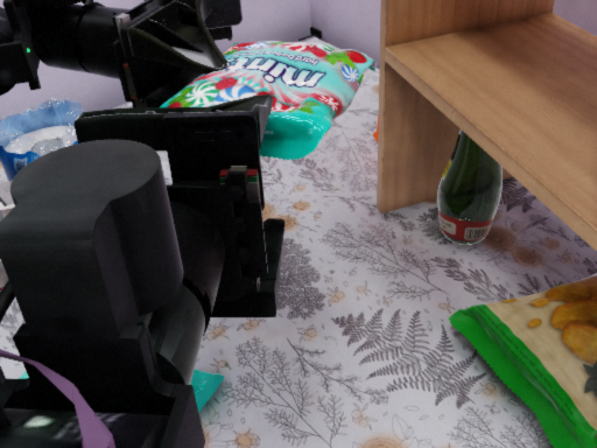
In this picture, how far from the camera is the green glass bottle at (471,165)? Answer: 695 mm
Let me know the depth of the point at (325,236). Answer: 793 mm
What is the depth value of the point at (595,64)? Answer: 627 mm
